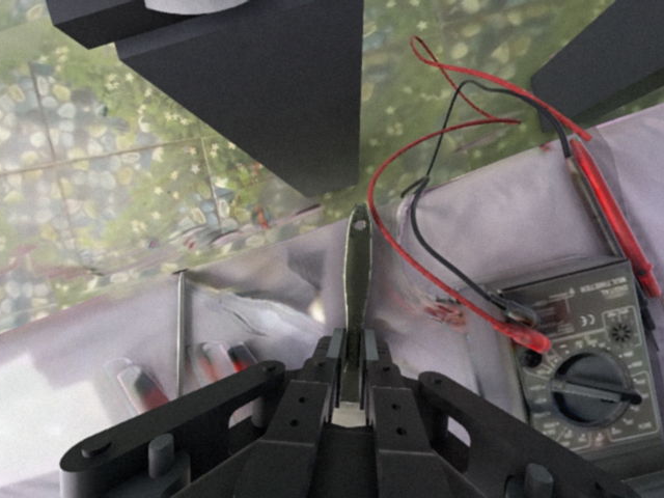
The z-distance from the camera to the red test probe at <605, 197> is 13.3 centimetres.
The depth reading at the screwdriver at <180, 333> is 15.9 centimetres.
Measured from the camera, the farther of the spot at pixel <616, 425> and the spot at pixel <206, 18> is the spot at pixel <206, 18>.
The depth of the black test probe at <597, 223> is 13.4 centimetres.
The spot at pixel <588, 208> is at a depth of 13.4 centimetres.
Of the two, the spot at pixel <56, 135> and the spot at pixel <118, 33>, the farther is the spot at pixel <56, 135>.
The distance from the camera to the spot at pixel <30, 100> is 79.9 centimetres.
